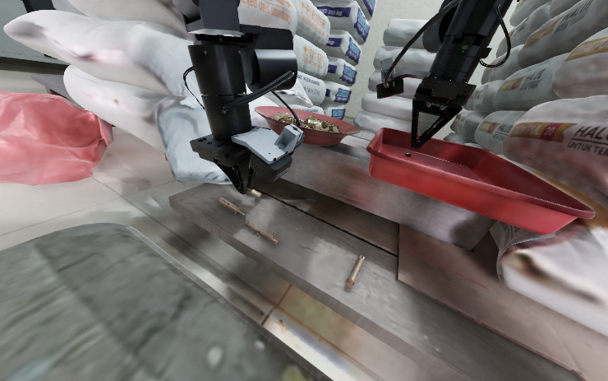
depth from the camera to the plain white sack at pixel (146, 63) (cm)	34
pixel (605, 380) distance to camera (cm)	20
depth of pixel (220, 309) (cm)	9
